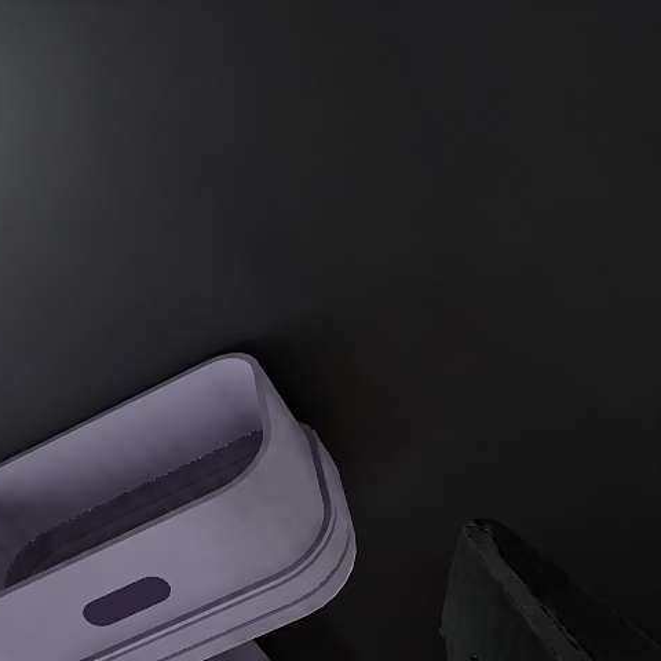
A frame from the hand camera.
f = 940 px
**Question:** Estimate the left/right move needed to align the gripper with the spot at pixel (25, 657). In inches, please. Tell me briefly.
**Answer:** Looks like 1.3 inches left.

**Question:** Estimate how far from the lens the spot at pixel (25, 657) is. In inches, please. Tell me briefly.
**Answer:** About 6.4 inches from the camera.

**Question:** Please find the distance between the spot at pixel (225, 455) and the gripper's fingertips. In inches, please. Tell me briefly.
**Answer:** Roughly 3.8 inches.

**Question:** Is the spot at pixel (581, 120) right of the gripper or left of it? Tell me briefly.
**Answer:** I'm going with right.

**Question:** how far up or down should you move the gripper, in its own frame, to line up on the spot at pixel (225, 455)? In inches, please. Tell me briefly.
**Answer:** Move 2.0 inches down.

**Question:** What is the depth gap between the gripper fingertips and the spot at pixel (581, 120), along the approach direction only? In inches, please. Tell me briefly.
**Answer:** Approx. 3.4 inches.

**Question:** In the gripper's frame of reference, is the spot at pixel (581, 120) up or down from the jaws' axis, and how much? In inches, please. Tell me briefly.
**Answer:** Jog 0.8 inches up.

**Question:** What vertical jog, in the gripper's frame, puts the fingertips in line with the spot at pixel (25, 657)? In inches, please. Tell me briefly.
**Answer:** About 2.4 inches down.

